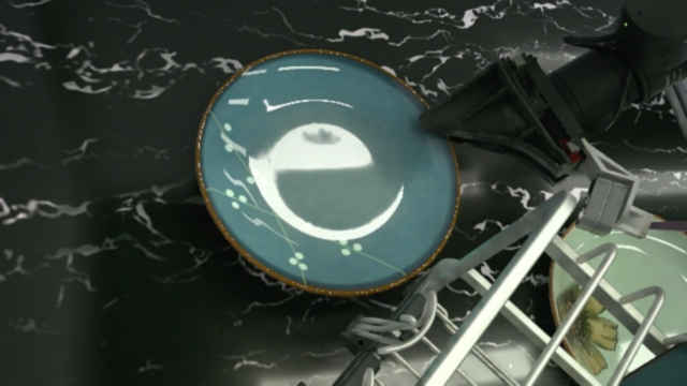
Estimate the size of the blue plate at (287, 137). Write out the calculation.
Physical span ≈ 21.5 cm
Opposite edges: (205, 111), (450, 234)
Span in the image = √((450 - 205)² + (234 - 111)²) = 274 px
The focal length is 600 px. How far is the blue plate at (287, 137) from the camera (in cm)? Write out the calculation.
Distance = focal length · physical span / span in the image = 600 · 21.5 / 274 = 47.1 cm
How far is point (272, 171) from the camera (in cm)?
48.0
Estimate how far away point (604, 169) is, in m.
0.450
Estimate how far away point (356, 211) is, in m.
0.487
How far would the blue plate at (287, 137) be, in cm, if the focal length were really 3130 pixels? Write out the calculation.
Distance = focal length · physical span / span in the image = 3130 · 21.5 / 274 = 245.6 cm
